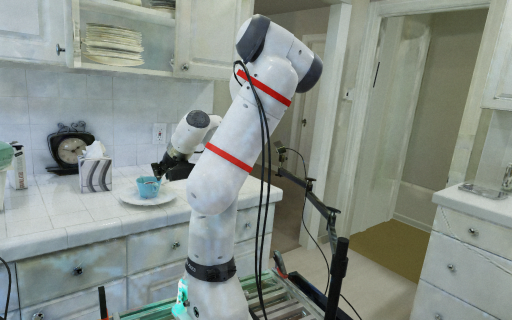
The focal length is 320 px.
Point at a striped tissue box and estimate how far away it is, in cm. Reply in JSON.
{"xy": [98, 169], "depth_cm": 124.0}
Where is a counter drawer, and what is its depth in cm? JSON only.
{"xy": [63, 277], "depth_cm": 97.5}
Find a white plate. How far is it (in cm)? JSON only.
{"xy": [170, 193], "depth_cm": 127.2}
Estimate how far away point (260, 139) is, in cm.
67.2
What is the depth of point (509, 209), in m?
1.53
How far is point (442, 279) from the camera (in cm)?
171.4
